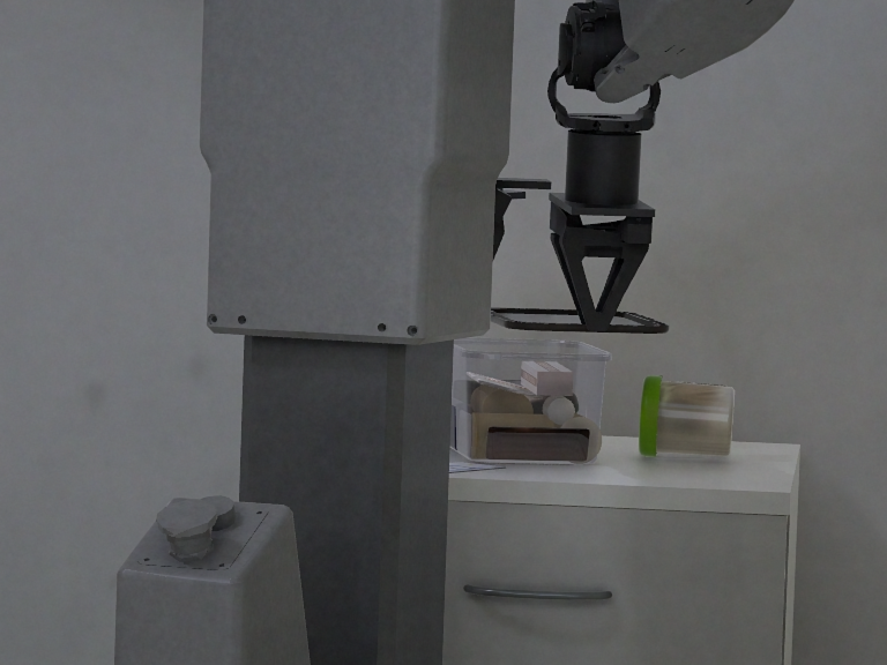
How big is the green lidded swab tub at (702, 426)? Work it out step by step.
Real size ≈ 6.4 cm
Opposite edges: (658, 416), (733, 421)
Apparent size = sqrt((733 - 658)^2 + (421 - 416)^2) = 75 px
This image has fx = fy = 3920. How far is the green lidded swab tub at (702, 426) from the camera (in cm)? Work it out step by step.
Distance = focal length * real size / apparent size = 3920 * 6.4 / 75 = 334.5 cm
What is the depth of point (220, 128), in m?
2.766
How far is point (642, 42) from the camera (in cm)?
295.4
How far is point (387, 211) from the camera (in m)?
2.732
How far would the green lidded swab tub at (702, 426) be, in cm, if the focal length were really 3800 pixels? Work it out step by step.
Distance = focal length * real size / apparent size = 3800 * 6.4 / 75 = 324.3 cm
